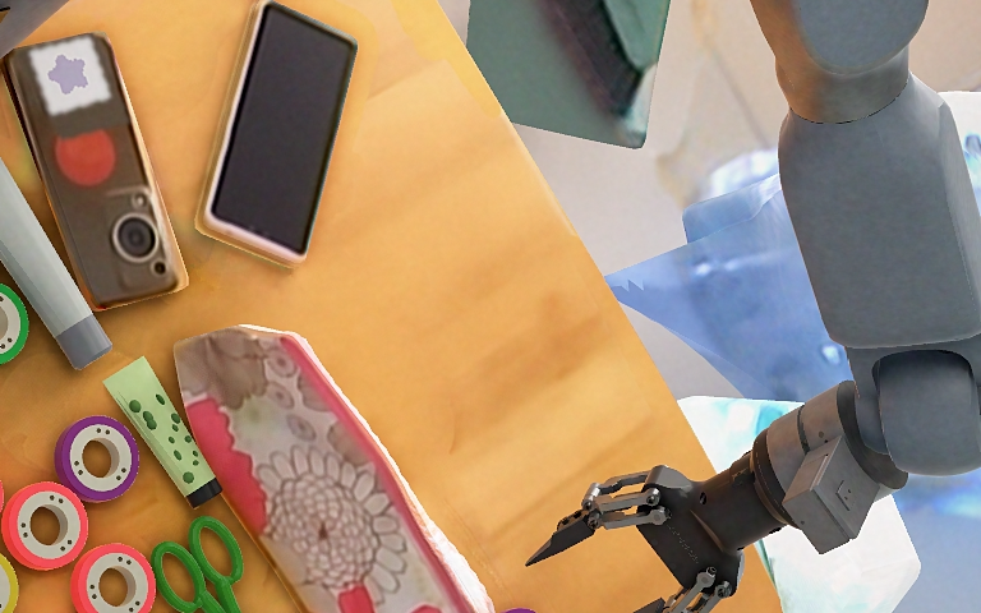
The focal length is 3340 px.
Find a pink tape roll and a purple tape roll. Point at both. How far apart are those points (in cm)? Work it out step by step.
Pink tape roll: pixel (136, 574), depth ≈ 204.6 cm
Purple tape roll: pixel (91, 425), depth ≈ 204.7 cm
Difference in the image plane ≈ 9.5 cm
Depth difference = 204.7 - 204.6 = 0.1 cm
Straight-line distance = sqrt(difference in the image plane^2 + depth difference^2) = sqrt(9.5^2 + 0.1^2) = 9.5 cm
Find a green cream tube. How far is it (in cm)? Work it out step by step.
Pixel: (129, 393)
Opposite edges: (122, 368), (201, 486)
Size in the image = sqrt((201 - 122)^2 + (486 - 368)^2) = 142 px
Real size ≈ 8.9 cm
Distance = focal length * real size / size in the image = 3340 * 8.9 / 142 = 209.3 cm
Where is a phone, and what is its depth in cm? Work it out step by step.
Pixel: (78, 125)
Opposite edges: (50, 41), (137, 301)
Size in the image = sqrt((137 - 50)^2 + (301 - 41)^2) = 274 px
Real size ≈ 17.1 cm
Distance = focal length * real size / size in the image = 3340 * 17.1 / 274 = 208.4 cm
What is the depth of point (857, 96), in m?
1.838
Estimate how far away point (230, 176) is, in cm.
213.1
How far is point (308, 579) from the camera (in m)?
2.090
